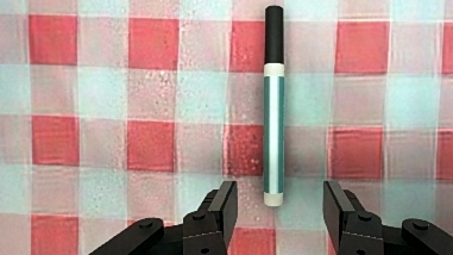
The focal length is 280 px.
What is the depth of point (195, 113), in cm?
22.4
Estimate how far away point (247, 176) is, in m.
0.224
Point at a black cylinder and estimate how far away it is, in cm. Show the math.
Pixel: (274, 36)
Opposite edges: (274, 5), (274, 62)
Span in pixels = 62 − 5 = 57 px
True span ≈ 4.2 cm
Distance from the camera = focal length × true span / span in pixels = 280 × 4.2 / 57 = 20.6 cm
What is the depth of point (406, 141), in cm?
21.9
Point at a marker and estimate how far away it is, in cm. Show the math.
Pixel: (271, 89)
Opposite edges: (273, 63), (273, 205)
Span in pixels = 205 − 63 = 142 px
True span ≈ 10.5 cm
Distance from the camera = focal length × true span / span in pixels = 280 × 10.5 / 142 = 20.7 cm
